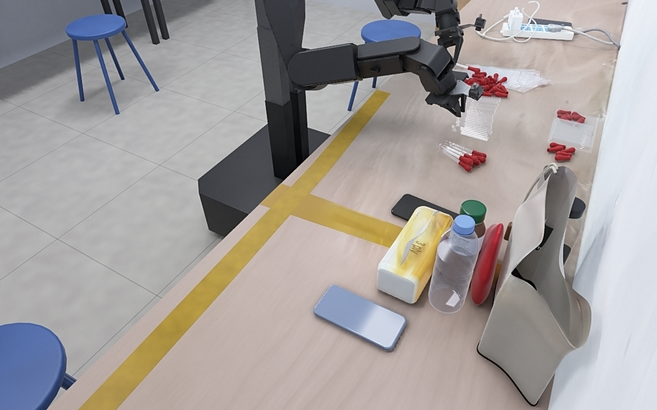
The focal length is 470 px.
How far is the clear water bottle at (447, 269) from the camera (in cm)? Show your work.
Physical size: about 6.4 cm
Edges: (433, 266), (472, 275)
Size in the image = sqrt((472 - 433)^2 + (275 - 266)^2) = 40 px
Depth = focal length * physical size / size in the image = 470 * 6.4 / 40 = 75.2 cm
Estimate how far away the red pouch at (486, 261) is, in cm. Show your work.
Physical size: about 15.0 cm
Edges: (476, 304), (496, 223)
Size in the image = sqrt((496 - 476)^2 + (304 - 223)^2) = 83 px
Depth = focal length * physical size / size in the image = 470 * 15.0 / 83 = 84.9 cm
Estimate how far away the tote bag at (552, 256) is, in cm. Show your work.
Physical size: about 35.6 cm
Edges: (520, 392), (573, 173)
Size in the image = sqrt((573 - 520)^2 + (392 - 173)^2) = 225 px
Depth = focal length * physical size / size in the image = 470 * 35.6 / 225 = 74.4 cm
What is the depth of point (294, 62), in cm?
114.2
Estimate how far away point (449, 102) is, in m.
1.13
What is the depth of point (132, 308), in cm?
175.6
